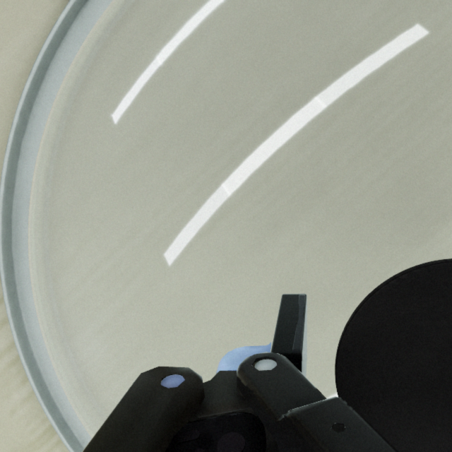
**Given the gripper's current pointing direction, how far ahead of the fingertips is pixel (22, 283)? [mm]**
Along the tool axis, pixel (22, 283) sits beyond the tool tip by 22 millimetres.

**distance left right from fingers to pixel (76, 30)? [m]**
I need to move sideways to line up with pixel (76, 30), and the move is 0.101 metres left.

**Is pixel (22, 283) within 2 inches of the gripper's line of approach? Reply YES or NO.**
NO

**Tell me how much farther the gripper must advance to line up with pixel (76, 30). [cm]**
Depth-wise, along the approach, pixel (76, 30) lies in front of the fingers by 2.2 centimetres.

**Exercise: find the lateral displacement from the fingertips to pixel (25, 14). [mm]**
I need to move sideways to line up with pixel (25, 14), and the move is 122 millimetres left.

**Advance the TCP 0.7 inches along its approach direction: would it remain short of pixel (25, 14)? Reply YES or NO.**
YES

